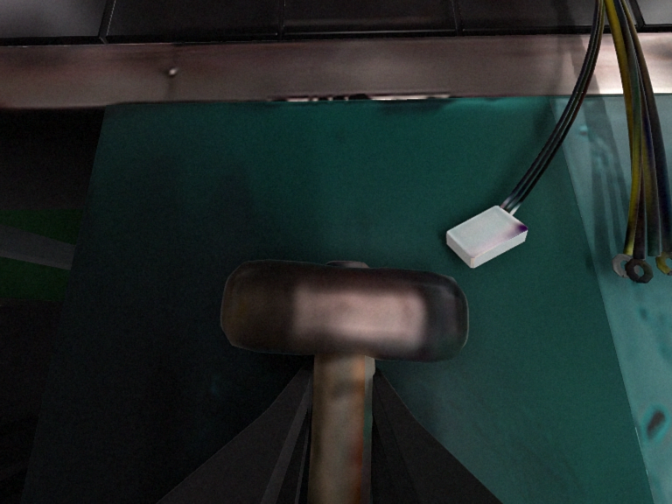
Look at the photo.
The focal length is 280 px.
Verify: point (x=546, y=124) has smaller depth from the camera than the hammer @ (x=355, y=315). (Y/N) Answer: N
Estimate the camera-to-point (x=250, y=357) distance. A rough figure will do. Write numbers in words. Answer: five inches
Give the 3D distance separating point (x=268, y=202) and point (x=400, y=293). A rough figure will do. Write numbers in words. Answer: three inches
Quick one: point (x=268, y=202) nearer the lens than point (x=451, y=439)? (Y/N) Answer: N
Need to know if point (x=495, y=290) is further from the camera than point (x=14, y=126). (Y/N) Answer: N
